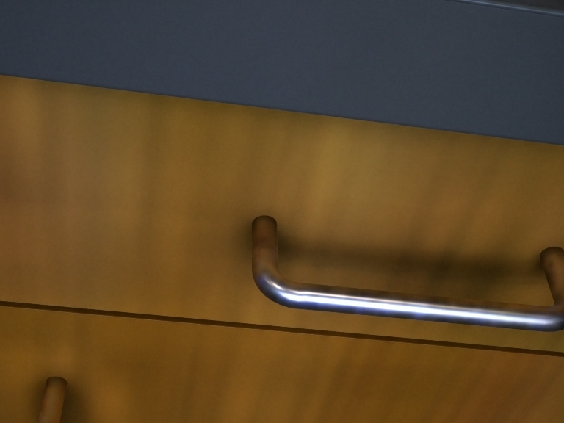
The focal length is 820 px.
Of the spot at pixel <181, 130> and the spot at pixel <15, 374>, the one in front from the camera's view is the spot at pixel <181, 130>.
In camera coordinates, the spot at pixel <561, 323> has a depth of 25.6 cm.
A string stretched from the spot at pixel <539, 242> to the spot at pixel <181, 130> would measure 12.5 cm.
